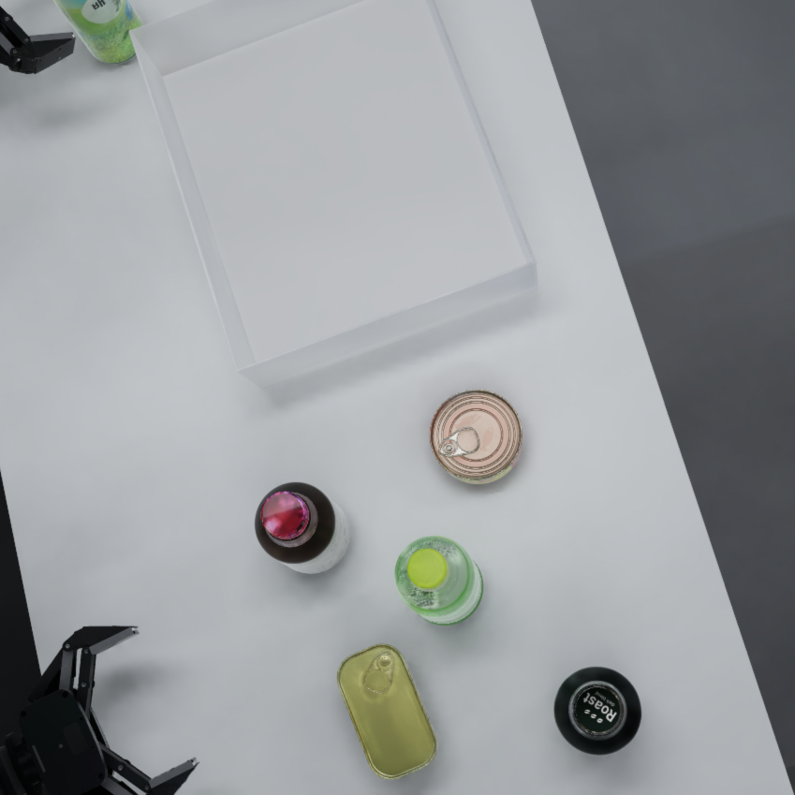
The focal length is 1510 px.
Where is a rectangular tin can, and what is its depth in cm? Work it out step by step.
Location: (404, 738)
Edges: (362, 649), (411, 772)
Apparent span = sqrt((411 - 362)^2 + (772 - 649)^2) = 132 px
True span: about 10.2 cm
Distance from the camera = focal length * true span / apparent span = 1510 * 10.2 / 132 = 116.7 cm
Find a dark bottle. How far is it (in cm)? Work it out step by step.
Location: (316, 552)
Edges: (272, 557), (331, 499)
Apparent span = sqrt((331 - 272)^2 + (557 - 499)^2) = 83 px
True span: about 6.6 cm
Distance from the camera = focal length * true span / apparent span = 1510 * 6.6 / 83 = 120.1 cm
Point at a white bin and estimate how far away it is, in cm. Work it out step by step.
Location: (401, 227)
Edges: (187, 216), (475, 105)
Apparent span = sqrt((475 - 187)^2 + (216 - 105)^2) = 309 px
True span: about 27.9 cm
Distance from the camera = focal length * true span / apparent span = 1510 * 27.9 / 309 = 136.3 cm
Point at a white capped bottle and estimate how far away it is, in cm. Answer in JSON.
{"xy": [103, 30], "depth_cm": 135.5}
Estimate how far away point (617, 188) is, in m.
2.15
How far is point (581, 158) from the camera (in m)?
1.34
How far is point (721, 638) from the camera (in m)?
1.22
